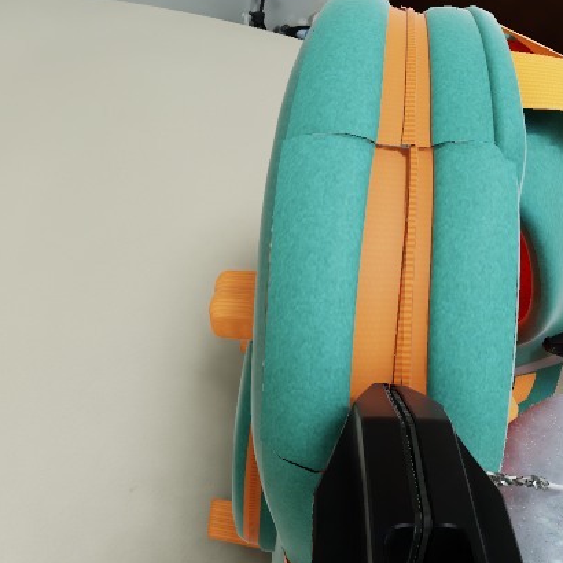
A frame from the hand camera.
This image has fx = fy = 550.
At what distance from the camera does the spot at [89, 177] appear? Give it in centimeters. -> 47.8 cm
Please report the distance between the lens and the spot at [238, 306]. Give it in centimeters. -> 23.9 cm
How far does the spot at [85, 32] lie from the point of view of this shot? Give it in centimeters. -> 72.8 cm
